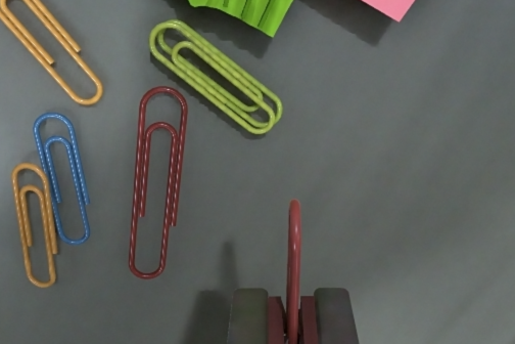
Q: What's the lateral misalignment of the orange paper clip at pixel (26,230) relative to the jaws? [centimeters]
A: left: 5.9 centimeters
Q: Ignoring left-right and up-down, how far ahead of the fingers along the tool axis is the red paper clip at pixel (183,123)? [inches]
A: 1.8 inches
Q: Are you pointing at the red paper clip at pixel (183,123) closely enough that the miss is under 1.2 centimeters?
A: no
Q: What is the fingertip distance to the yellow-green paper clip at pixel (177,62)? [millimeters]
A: 58 millimeters
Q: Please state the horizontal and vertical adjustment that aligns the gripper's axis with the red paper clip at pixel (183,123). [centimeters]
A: left: 2.2 centimeters / up: 1.3 centimeters
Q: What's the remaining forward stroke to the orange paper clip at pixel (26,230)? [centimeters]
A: 3.6 centimeters
